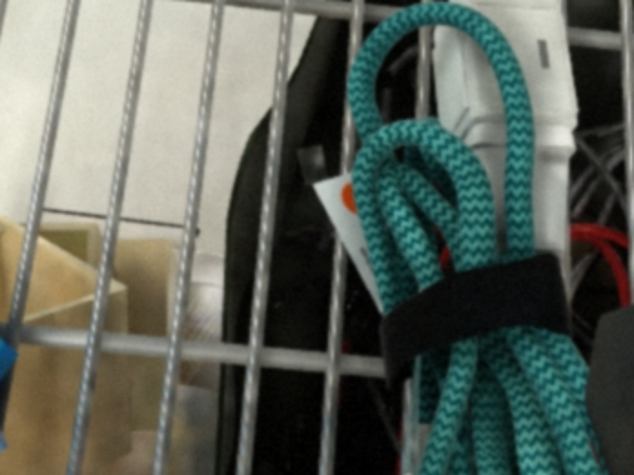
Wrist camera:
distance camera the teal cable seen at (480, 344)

20.0 cm

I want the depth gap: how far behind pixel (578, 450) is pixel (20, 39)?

84.4 cm

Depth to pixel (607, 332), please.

9.0 cm

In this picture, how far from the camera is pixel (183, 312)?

23.5 cm

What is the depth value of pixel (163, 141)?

100.1 cm

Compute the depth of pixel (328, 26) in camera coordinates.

40.1 cm

